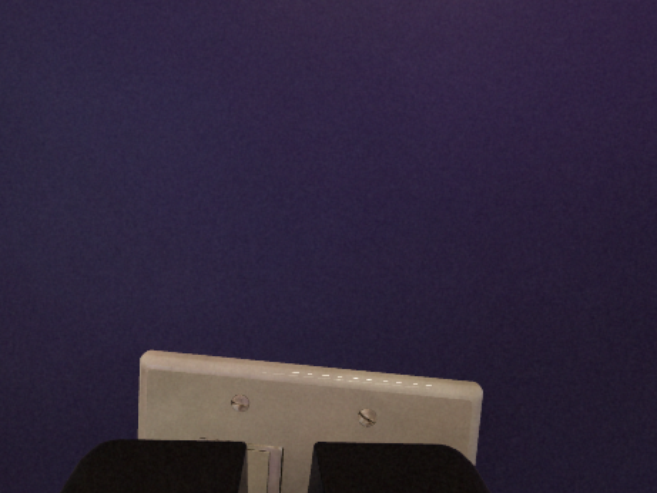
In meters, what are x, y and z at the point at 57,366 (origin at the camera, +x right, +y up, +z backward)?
(-0.109, -0.048, -0.142)

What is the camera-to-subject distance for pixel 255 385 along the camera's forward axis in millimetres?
137

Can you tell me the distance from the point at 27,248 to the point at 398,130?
0.148 metres

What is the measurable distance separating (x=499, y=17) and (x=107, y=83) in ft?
0.455

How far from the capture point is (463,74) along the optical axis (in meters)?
0.131

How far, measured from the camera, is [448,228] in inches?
5.42

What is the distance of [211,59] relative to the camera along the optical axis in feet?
0.422

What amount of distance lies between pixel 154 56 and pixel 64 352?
120mm

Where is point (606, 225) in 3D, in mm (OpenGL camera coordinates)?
(92, 7, -138)

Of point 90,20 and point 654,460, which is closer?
point 90,20

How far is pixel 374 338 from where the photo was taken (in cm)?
14.2

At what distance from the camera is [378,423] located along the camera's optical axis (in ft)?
0.459

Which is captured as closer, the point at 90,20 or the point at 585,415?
the point at 90,20

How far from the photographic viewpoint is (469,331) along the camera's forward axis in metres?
0.142

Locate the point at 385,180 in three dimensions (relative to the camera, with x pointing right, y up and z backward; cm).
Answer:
(1.9, 2.3, -13.5)

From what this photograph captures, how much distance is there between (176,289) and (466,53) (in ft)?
0.435

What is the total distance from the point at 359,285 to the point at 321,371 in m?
0.034

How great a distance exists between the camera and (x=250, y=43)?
12.8cm

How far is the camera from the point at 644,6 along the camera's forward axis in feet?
0.427

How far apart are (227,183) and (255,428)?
91 millimetres
